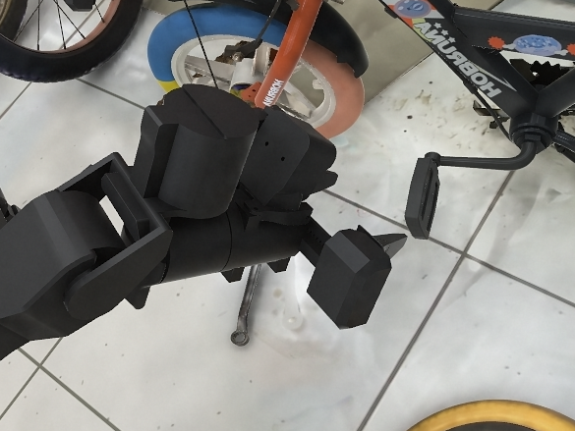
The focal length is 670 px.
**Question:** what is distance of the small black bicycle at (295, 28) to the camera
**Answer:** About 657 millimetres.

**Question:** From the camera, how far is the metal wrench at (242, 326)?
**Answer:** That's 815 millimetres.

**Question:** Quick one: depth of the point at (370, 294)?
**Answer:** About 452 millimetres from the camera.

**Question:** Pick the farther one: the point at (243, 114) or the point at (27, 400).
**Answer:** I think the point at (27, 400).

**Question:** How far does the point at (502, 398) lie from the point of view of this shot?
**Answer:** It's 702 millimetres away.

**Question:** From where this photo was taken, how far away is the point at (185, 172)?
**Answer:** It's about 385 millimetres away.

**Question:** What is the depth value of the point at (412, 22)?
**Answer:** The depth is 646 millimetres.

